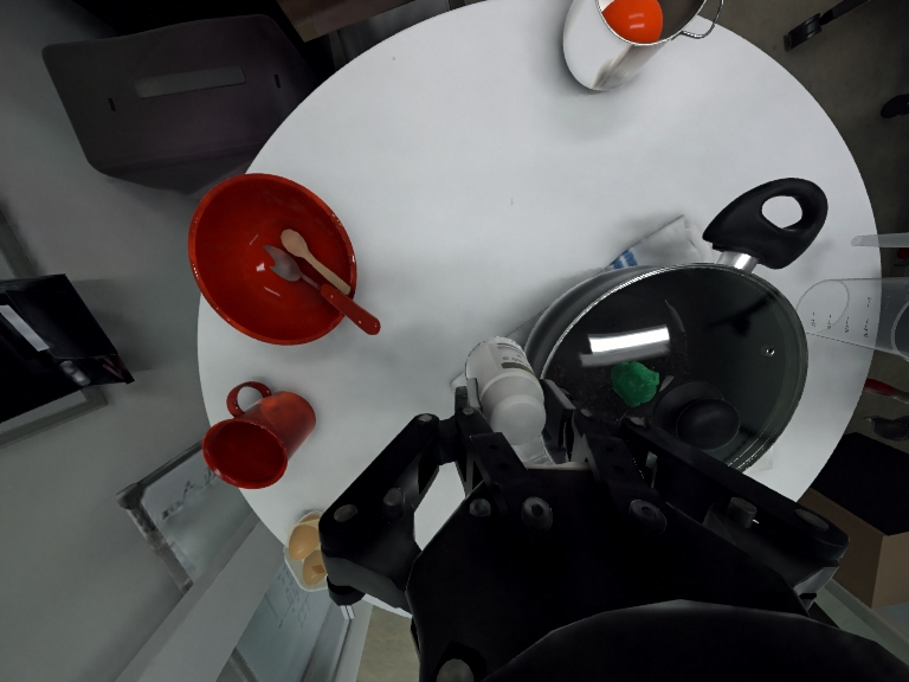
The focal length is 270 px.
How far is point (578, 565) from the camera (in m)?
0.060
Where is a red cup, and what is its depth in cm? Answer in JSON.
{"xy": [263, 459], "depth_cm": 34.0}
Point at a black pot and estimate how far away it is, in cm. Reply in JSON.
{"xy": [760, 238], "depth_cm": 21.2}
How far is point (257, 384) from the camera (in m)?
0.334
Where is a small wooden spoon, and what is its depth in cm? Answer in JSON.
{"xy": [291, 244], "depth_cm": 30.0}
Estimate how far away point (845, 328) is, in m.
0.294
